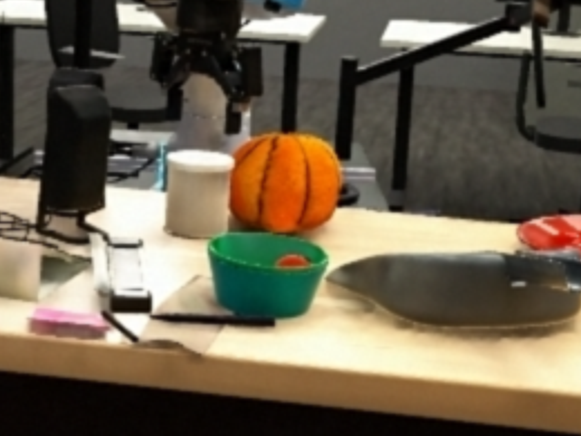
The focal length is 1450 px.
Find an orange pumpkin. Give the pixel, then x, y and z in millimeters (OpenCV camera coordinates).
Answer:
[291, 173], at (1, -52, 1681)

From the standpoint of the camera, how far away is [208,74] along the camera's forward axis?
5.338 feet

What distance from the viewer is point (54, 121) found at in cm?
158.2

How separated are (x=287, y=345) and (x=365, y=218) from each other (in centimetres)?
51.0

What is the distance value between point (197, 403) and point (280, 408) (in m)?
0.075

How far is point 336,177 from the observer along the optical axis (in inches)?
67.76

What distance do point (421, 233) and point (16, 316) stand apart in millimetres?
585

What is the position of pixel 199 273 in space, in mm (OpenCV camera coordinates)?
(-96, 59, 1525)

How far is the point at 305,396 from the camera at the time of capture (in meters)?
1.287

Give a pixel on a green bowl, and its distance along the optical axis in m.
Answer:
[244,267], 1.366 m

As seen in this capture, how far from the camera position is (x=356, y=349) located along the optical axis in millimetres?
1326

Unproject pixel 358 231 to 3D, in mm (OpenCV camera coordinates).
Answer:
(81, 16, 1744)

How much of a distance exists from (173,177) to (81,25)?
864 millimetres

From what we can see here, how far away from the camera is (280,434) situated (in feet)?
4.291

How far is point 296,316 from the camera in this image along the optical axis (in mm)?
1400

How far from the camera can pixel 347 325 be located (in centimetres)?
139.3
